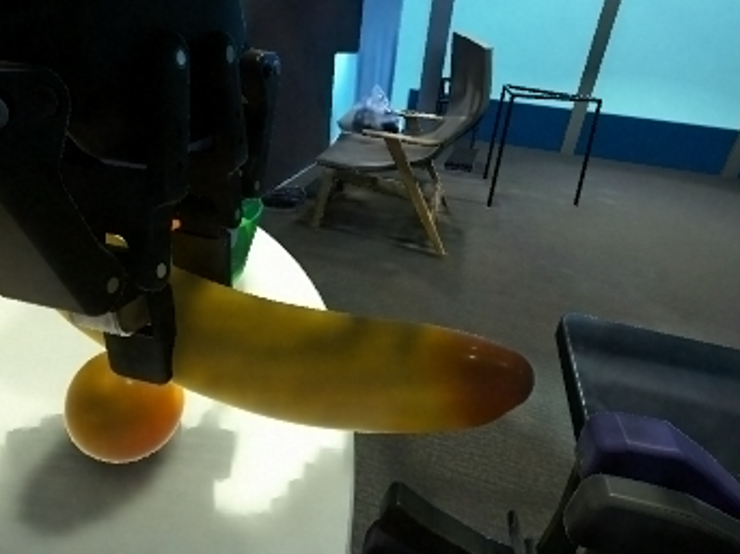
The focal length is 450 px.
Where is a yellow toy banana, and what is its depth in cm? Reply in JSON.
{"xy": [432, 395], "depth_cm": 11.8}
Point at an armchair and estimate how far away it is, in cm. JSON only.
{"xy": [398, 149], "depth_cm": 203.4}
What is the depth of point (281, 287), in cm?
42.4
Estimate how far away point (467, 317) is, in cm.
174.5
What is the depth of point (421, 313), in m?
1.743
